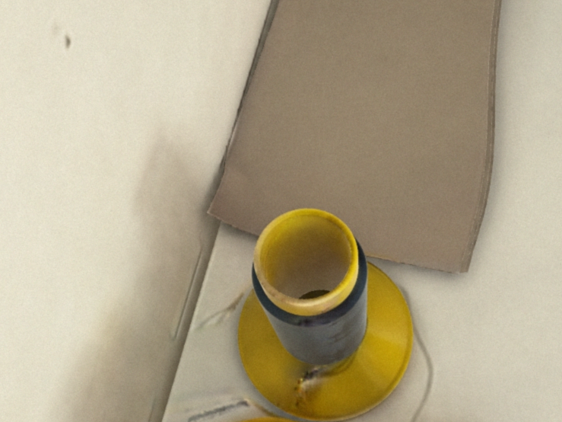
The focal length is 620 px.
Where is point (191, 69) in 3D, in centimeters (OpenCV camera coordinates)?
(-3.3, -5.2, 23.6)

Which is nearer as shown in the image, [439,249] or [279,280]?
[279,280]

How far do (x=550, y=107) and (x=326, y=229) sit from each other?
0.501 ft

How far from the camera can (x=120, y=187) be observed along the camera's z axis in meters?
0.194

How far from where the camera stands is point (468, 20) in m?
0.303

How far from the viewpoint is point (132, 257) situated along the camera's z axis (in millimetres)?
210

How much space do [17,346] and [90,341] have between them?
3.8 cm

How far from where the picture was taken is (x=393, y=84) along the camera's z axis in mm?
294

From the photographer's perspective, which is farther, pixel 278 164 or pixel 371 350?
pixel 278 164

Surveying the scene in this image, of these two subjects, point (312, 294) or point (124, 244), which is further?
point (312, 294)

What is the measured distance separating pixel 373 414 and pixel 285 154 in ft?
0.392

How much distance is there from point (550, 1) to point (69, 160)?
0.806 ft

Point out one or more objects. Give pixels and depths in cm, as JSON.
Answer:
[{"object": "taupe sheet", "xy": [489, 130], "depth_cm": 27.6}]

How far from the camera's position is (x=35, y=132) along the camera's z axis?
0.484 ft

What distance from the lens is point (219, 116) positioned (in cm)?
27.5

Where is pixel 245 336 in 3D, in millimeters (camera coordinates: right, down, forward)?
(-15, 51, 250)

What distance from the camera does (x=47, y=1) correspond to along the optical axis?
146 millimetres

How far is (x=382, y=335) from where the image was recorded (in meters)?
0.236
